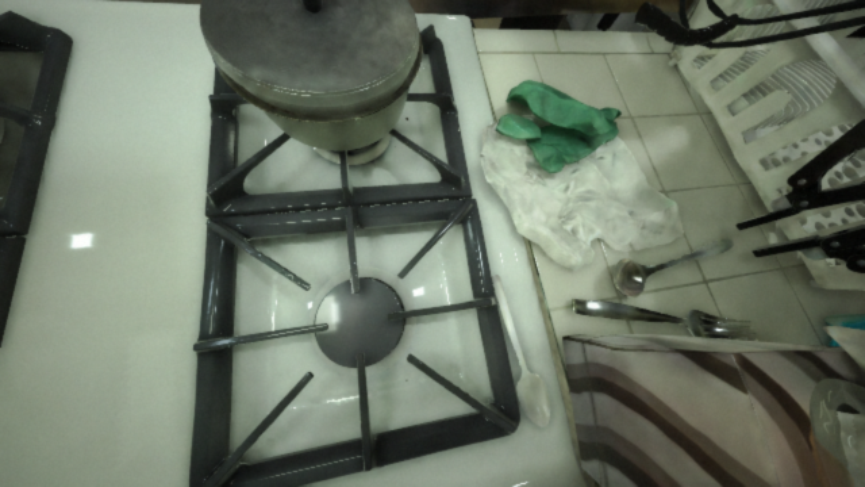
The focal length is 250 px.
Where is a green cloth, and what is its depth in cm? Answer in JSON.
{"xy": [565, 142], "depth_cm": 29.0}
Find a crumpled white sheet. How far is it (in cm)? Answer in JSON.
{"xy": [575, 196], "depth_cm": 28.2}
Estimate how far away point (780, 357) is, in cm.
12.3
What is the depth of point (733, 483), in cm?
11.7
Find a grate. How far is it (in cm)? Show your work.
Pixel: (298, 472)
Opposite edges: (197, 357), (502, 331)
Span in pixels = √((502 - 197)² + (357 - 331)²) = 306 px
Actual span ≈ 26.1 cm
Depth = focal length × actual span / span in pixels = 250 × 26.1 / 306 = 21.3 cm
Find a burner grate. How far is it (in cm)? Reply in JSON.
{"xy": [220, 167], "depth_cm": 25.0}
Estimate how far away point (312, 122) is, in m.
0.187
